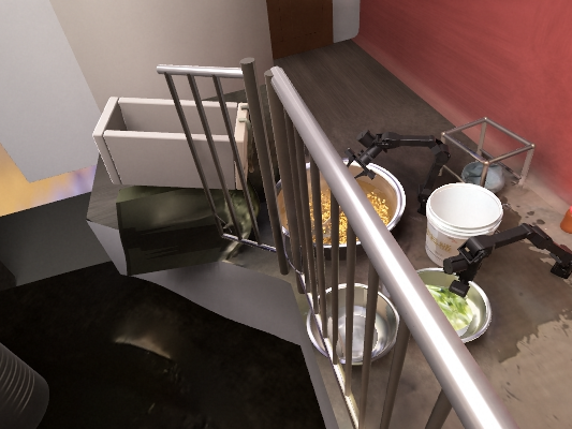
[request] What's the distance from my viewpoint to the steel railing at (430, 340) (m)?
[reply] 0.47 meters
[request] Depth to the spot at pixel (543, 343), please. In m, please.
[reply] 1.49 meters
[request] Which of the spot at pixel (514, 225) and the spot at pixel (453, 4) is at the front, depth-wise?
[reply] the spot at pixel (514, 225)
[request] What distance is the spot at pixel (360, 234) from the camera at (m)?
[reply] 0.62 meters
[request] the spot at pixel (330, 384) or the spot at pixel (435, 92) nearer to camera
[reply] the spot at pixel (330, 384)
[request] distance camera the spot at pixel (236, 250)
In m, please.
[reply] 2.04 meters
